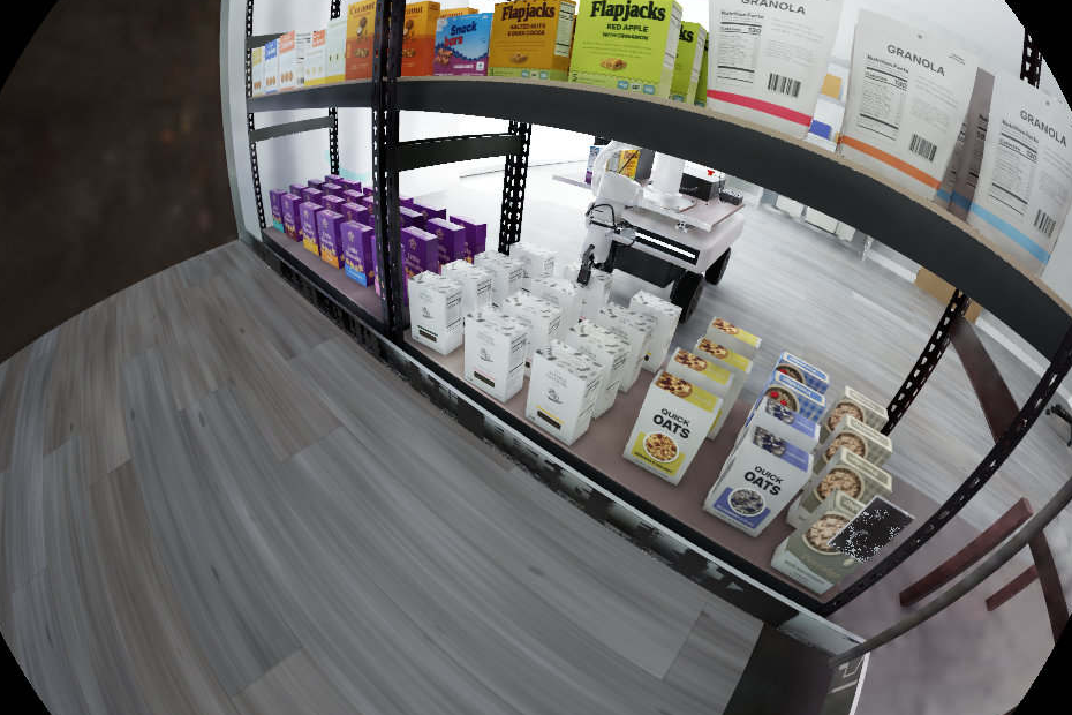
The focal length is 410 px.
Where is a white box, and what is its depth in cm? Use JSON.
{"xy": [556, 405], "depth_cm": 79.1}
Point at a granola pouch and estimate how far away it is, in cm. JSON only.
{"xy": [886, 85], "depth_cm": 26.7}
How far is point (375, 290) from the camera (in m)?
1.229
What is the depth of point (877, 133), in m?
0.301
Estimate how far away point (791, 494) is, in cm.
57.9
